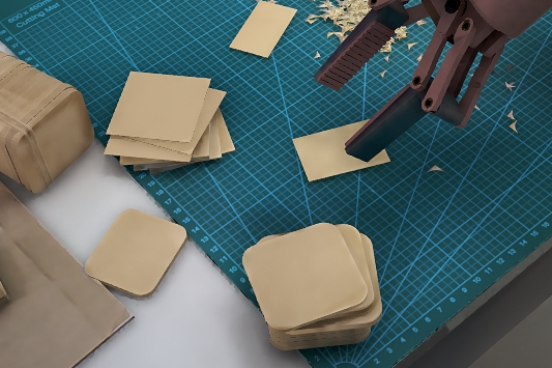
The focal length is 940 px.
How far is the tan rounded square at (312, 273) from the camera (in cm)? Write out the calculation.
True span: about 5.9 cm
Edges: (254, 294), (353, 259)
Apparent span = sqrt((353 - 254)^2 + (294 - 259)^2) = 105 px
Distance = focal length * true span / apparent span = 940 * 5.9 / 105 = 52.8 cm
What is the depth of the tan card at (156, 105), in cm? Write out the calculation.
True span: about 6.0 cm
Edges: (118, 102), (200, 110)
Apparent span = sqrt((200 - 118)^2 + (110 - 102)^2) = 82 px
Distance = focal length * true span / apparent span = 940 * 6.0 / 82 = 68.8 cm
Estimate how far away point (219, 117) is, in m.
0.656
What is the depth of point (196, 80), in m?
0.662
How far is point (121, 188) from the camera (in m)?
0.630
